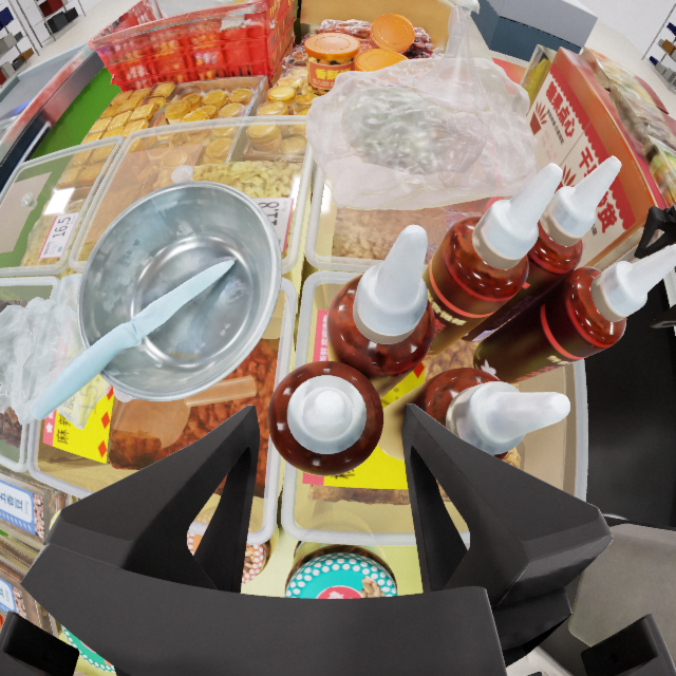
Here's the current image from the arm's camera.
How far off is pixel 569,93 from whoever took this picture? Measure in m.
1.115 m

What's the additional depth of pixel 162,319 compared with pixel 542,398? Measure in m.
0.179 m

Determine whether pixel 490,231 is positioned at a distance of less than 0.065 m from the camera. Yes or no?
no

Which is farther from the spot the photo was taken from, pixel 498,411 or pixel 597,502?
pixel 597,502

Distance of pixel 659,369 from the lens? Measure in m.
0.728 m

